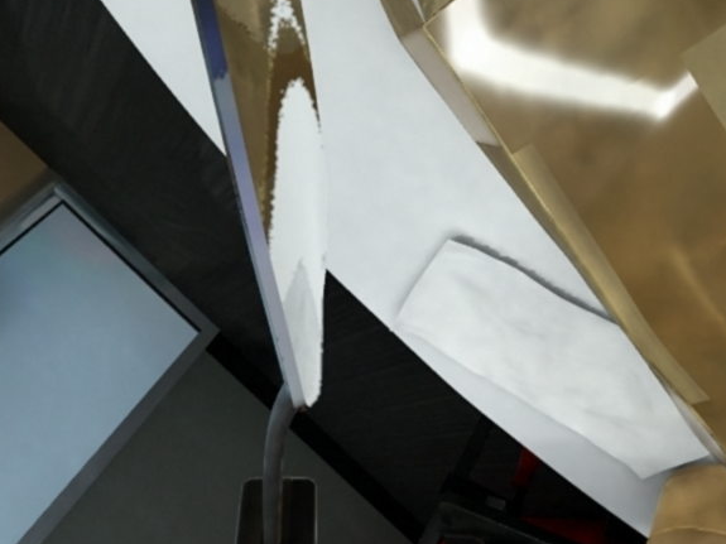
depth reading for the white napkin at pixel [504, 317] (cm):
41.3
distance camera to the metal utensil at pixel [272, 160] (cm):
4.5
distance from the metal utensil at pixel [272, 160] to the white napkin at pixel [504, 317] (cm):
38.2
the surface at [365, 112] depth value (cm):
36.3
sensor-to-surface at [61, 37] distance (cm):
167.9
less depth (the surface at [515, 515] vs the surface at [505, 54]):
surface at [505, 54]
front-most of the surface at [325, 337], the surface at [421, 330]:
surface at [421, 330]
the surface at [681, 240] range from camera (cm):
23.6
